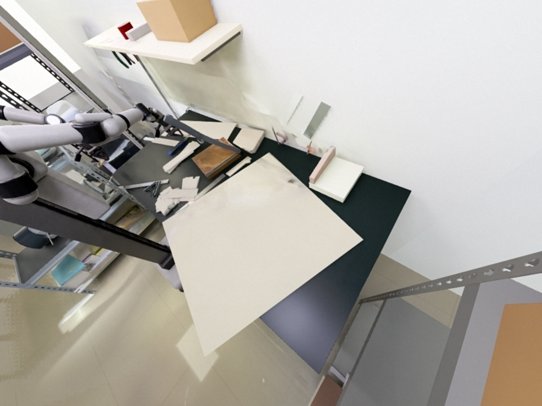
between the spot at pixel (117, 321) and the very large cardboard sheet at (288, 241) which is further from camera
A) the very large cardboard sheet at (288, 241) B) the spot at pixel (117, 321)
B
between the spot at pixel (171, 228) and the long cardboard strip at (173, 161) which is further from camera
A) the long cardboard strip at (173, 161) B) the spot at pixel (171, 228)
A
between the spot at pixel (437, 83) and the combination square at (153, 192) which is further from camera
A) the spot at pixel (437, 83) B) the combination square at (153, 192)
B
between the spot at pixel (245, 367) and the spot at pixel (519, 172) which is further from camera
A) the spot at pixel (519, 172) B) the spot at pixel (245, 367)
B
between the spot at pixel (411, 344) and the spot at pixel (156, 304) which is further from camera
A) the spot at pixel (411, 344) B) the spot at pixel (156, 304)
B
